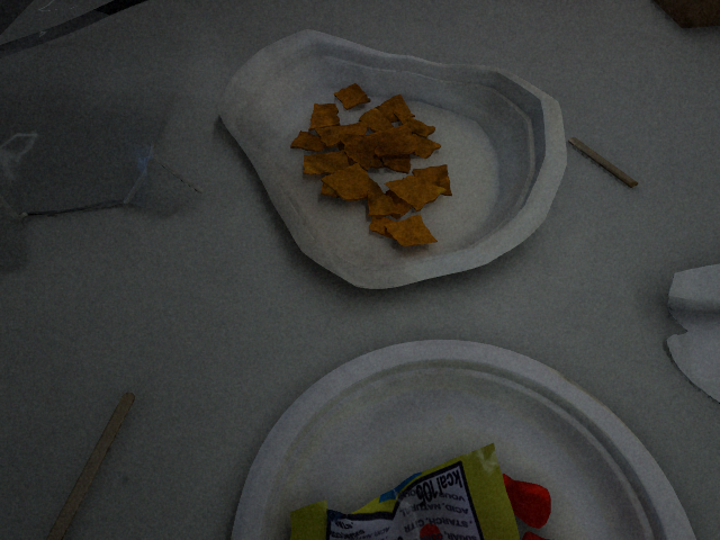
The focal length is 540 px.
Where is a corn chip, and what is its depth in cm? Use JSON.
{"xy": [415, 127], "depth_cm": 32.9}
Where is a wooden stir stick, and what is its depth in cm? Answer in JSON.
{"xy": [104, 441], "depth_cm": 21.2}
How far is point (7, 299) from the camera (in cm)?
26.0
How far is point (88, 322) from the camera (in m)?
0.25
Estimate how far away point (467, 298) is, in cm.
25.4
